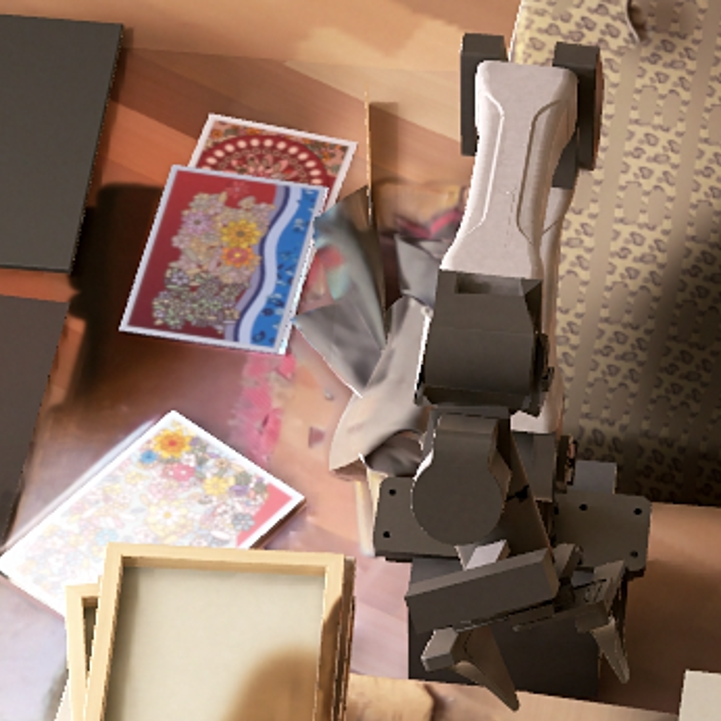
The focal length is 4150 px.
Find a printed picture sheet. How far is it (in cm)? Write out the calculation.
Position in the image: (226, 286)
Endpoints: (158, 210), (312, 262)
Apparent span = sqrt((312 - 158)^2 + (262 - 210)^2) = 163 px
Actual span: about 13.6 cm
Distance from the camera = focal length * actual span / apparent span = 4150 * 13.6 / 163 = 346.3 cm
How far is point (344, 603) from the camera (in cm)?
277.1
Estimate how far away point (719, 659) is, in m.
3.100
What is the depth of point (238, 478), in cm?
317.7
